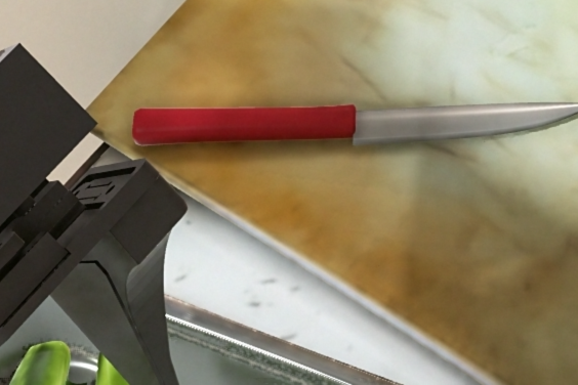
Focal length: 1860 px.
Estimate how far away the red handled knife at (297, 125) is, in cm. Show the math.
Actual size ~ 19.4 cm
Opposite edges: (132, 127), (555, 122)
Apparent size = sqrt((555 - 132)**2 + (127 - 122)**2) = 423 px
Distance from the camera = focal length * actual size / apparent size = 1860 * 19.4 / 423 = 85.3 cm
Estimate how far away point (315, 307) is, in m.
0.812
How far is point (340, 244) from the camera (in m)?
0.815
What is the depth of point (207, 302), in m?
0.823
